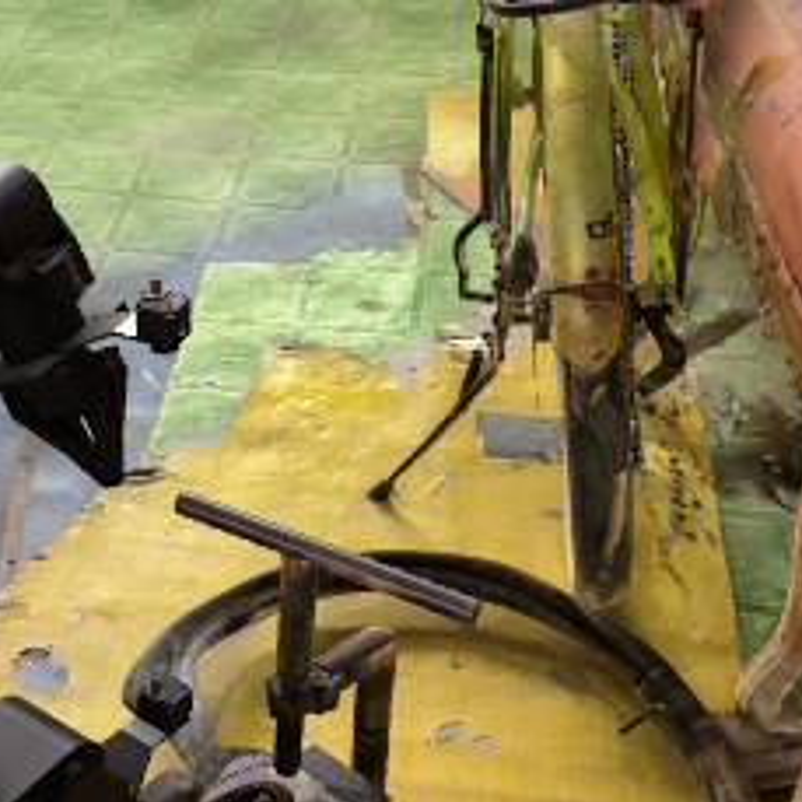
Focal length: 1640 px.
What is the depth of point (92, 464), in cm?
103.1
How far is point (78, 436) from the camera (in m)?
1.033
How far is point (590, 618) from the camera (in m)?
1.497
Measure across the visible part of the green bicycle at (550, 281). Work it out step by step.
Physical size ≈ 21.3 cm
Endpoints: (455, 260), (679, 311)
Size in the image = sqrt((679 - 455)^2 + (311 - 260)^2) = 230 px
